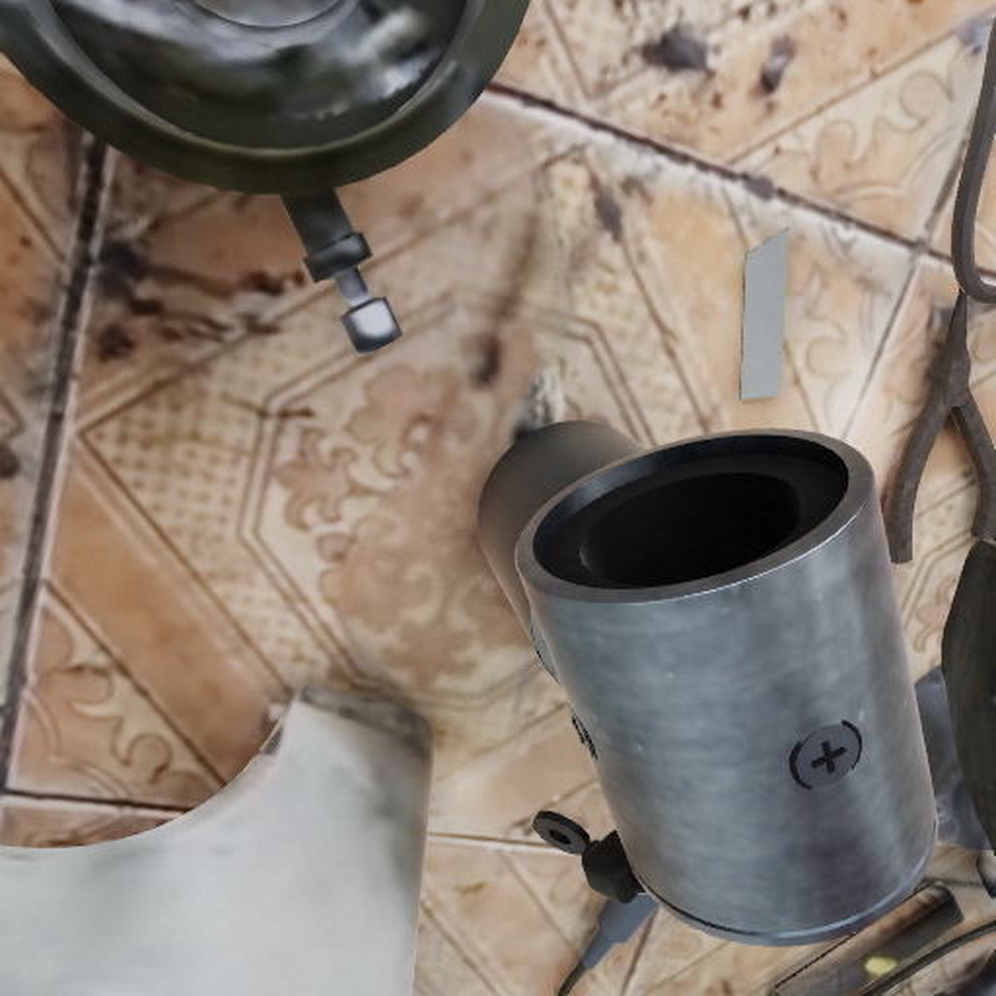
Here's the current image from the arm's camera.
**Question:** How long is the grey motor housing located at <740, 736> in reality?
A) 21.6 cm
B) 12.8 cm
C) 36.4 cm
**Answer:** B) 12.8 cm

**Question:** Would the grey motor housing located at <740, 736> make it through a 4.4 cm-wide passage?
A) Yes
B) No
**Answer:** B) No

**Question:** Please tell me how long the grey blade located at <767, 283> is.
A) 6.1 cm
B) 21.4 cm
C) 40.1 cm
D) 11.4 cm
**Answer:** A) 6.1 cm

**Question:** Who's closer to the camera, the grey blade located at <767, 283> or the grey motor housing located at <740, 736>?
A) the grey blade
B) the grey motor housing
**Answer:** B) the grey motor housing

